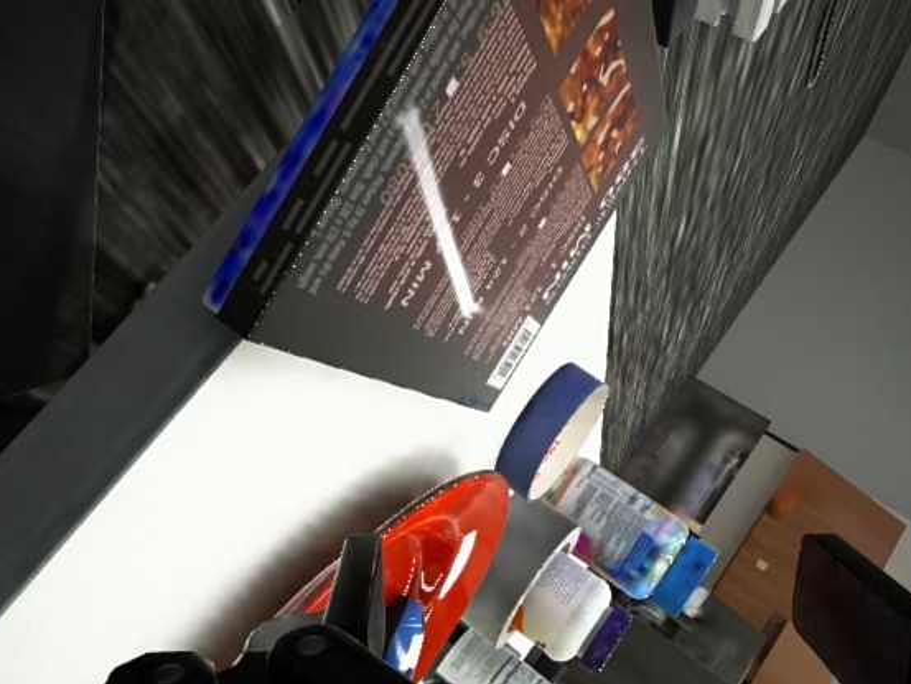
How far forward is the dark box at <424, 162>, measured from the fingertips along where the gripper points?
That'd be 27mm.
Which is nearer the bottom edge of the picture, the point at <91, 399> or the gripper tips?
The gripper tips are nearer the bottom of the picture than the point at <91, 399>.
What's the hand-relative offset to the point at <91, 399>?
113mm to the left, 28mm up and 26mm forward.
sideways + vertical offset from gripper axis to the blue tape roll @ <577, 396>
In the tool frame, pointing the fingers straight at the blue tape roll @ <577, 396> calls for a shift of 49mm to the right and 31mm down.
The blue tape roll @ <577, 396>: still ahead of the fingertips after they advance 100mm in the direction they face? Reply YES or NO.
YES
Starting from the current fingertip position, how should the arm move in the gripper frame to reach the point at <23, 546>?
Move the gripper 124mm to the left, 1mm down and 7mm forward.
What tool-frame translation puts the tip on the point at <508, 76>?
13mm to the left, 103mm up and 42mm forward to get there.
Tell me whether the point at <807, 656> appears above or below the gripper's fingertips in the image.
In the image, the point at <807, 656> is below the gripper's fingertips.
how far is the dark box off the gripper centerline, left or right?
Looks like 33mm to the left.
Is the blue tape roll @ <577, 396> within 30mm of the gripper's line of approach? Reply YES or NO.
NO
